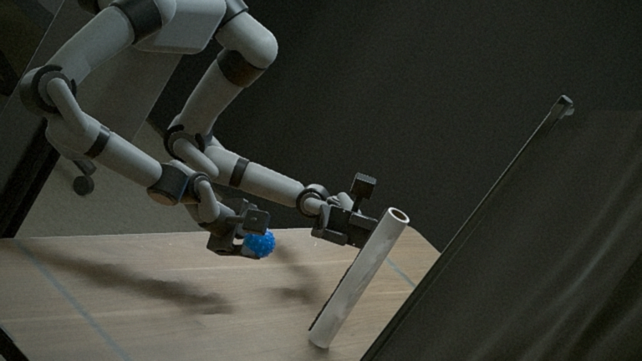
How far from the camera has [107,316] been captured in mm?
4227

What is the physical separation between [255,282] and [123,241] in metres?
0.300

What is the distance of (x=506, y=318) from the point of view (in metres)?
3.949

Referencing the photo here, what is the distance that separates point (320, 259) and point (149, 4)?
0.825 meters

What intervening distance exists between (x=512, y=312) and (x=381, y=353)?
1.186ft

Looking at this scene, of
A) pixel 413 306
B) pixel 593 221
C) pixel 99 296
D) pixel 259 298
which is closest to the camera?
pixel 413 306

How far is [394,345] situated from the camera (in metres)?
3.677

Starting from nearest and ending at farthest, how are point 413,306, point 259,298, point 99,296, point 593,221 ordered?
point 413,306, point 593,221, point 99,296, point 259,298

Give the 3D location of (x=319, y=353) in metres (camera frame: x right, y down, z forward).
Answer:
(-0.002, 0.331, 4.536)

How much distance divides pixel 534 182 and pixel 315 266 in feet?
4.320

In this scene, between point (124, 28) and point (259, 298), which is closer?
point (124, 28)

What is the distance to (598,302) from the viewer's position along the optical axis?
4.282 m

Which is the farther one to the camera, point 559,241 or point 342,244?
point 342,244

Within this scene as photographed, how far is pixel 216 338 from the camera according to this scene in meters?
4.368

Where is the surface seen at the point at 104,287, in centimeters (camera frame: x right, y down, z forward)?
(-39.3, 19.3, 431.1)

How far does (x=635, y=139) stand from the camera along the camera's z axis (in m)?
3.806

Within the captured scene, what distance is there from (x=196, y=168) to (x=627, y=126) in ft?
4.158

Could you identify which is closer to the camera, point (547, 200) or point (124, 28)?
point (547, 200)

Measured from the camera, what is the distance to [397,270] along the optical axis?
5053mm

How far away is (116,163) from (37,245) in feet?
0.697

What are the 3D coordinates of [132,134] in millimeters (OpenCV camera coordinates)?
(-371, -90, 4683)

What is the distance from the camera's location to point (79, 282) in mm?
4280

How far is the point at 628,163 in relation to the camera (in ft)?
12.600
